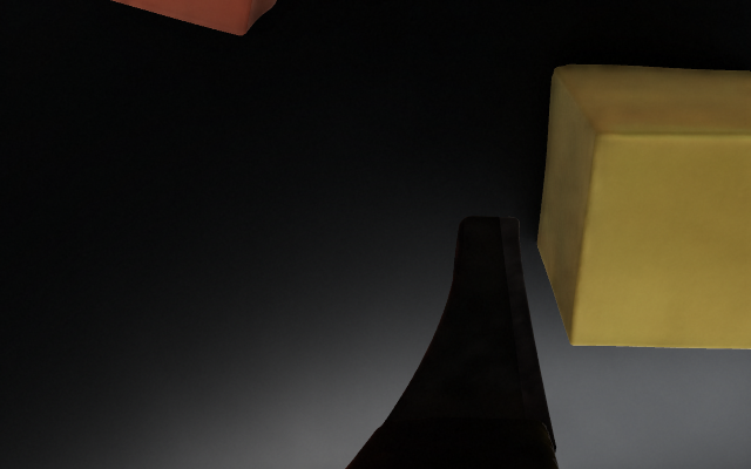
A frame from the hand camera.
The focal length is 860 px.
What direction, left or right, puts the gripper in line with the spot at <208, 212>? left
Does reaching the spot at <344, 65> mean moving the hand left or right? left
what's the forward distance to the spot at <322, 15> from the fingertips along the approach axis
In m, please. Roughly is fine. 0.05
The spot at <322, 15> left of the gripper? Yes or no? yes
